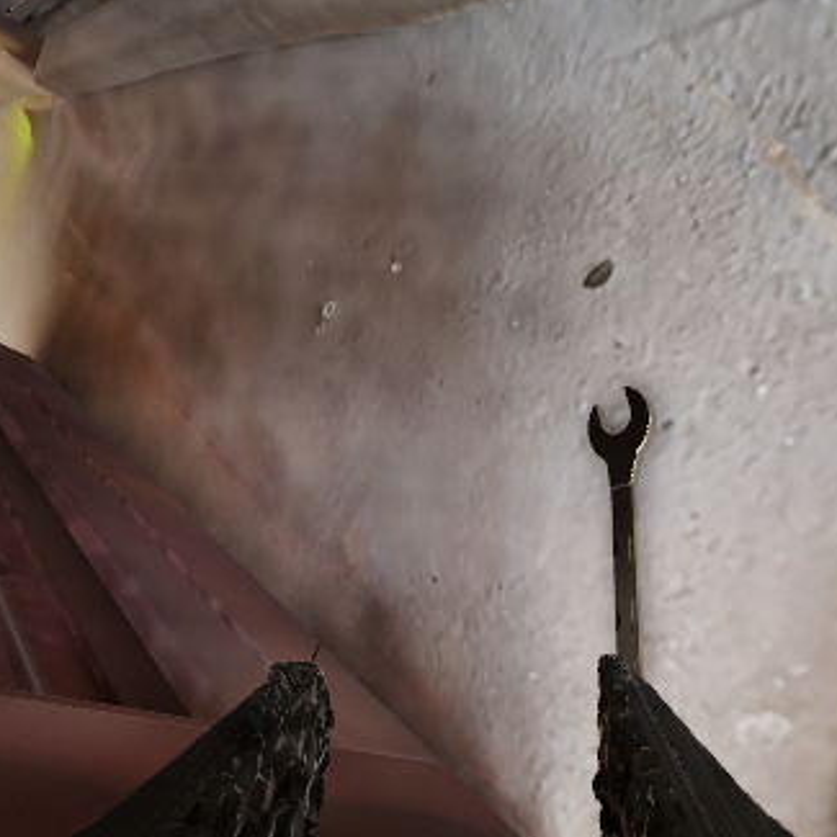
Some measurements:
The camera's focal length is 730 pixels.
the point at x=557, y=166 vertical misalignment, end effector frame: up 3.6cm
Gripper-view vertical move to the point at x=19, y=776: down
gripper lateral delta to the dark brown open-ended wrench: right 5.5cm
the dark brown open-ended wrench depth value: 29.4cm
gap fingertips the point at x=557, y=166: 33.1cm
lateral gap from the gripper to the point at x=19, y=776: left 11.0cm
